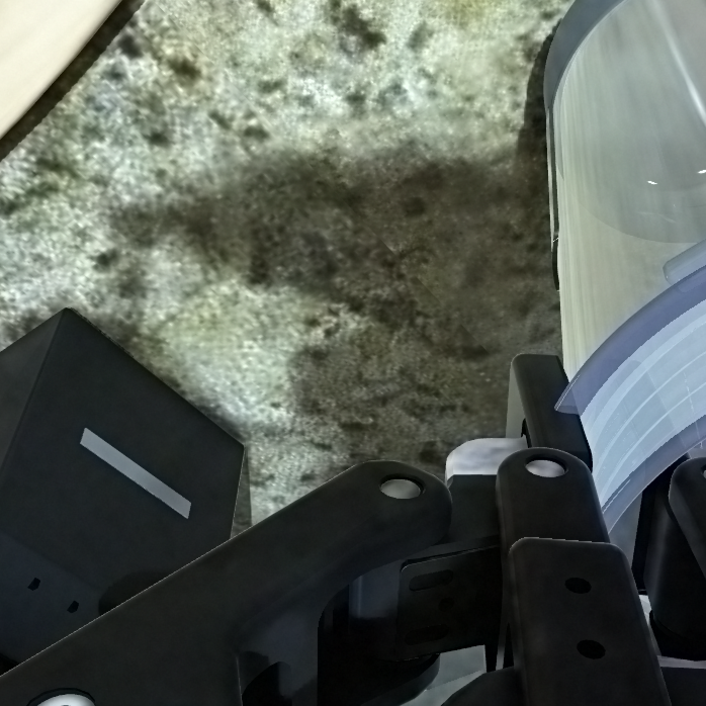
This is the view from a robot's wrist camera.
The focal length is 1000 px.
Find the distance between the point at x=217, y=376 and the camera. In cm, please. 38.7 centimetres
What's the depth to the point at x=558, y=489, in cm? 11.8 centimetres
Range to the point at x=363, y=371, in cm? 38.0 centimetres
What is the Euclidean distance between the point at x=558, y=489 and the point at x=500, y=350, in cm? 25.3 centimetres
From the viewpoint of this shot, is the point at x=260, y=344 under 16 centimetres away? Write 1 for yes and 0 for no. 0
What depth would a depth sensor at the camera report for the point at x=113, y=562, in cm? 32.5 centimetres
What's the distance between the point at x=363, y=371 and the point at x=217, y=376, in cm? 5.6 centimetres
